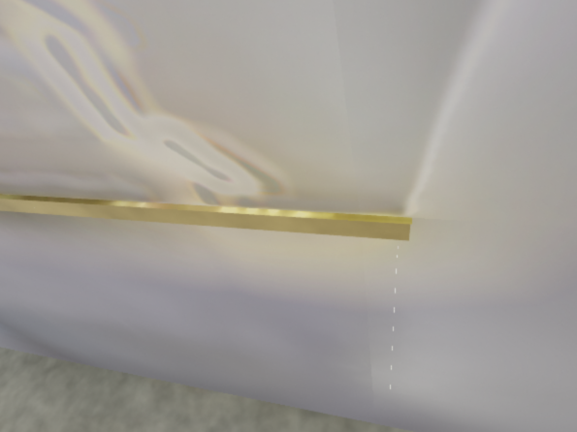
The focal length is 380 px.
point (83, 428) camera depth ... 0.976 m
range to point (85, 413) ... 1.001 m
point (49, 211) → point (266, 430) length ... 0.736 m
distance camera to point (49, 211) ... 0.396 m
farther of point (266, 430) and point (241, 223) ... point (266, 430)
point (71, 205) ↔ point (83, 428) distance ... 0.873 m
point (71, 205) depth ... 0.376 m
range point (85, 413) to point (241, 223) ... 0.974 m
